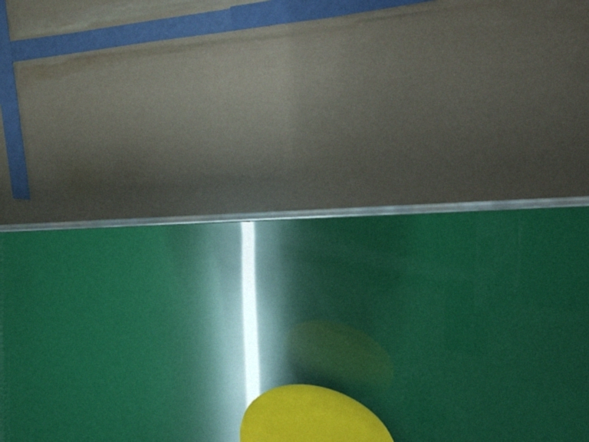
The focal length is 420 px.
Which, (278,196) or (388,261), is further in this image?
(278,196)

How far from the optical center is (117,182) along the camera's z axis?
20.9 centimetres

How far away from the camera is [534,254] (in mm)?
107

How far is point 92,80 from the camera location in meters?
0.205

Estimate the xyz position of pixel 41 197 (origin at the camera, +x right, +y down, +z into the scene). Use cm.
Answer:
(-13.2, -1.2, 22.0)

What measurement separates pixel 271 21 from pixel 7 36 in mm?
137

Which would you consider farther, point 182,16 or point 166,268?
point 182,16

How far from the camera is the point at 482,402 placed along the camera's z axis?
0.117 m

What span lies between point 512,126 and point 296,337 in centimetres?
12.2

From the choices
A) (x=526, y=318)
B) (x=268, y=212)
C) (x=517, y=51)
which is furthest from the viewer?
(x=517, y=51)

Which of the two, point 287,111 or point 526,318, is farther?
point 287,111

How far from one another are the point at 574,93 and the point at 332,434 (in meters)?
0.155

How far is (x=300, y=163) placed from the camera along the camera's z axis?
0.189m

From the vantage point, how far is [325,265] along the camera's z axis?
0.119 meters

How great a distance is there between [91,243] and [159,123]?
87mm

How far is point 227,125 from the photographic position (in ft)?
0.637

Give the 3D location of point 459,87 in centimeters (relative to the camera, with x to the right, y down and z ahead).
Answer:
(6.7, -5.4, 17.2)

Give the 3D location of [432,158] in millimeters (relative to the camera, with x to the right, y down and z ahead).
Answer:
(58, -26, 177)

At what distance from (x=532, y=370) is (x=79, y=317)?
13.9cm

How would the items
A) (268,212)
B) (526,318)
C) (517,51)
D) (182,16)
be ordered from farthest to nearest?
(182,16) → (517,51) → (268,212) → (526,318)

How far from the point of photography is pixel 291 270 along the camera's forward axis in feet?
0.399

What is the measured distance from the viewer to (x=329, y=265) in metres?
0.119

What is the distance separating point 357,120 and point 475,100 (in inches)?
1.89
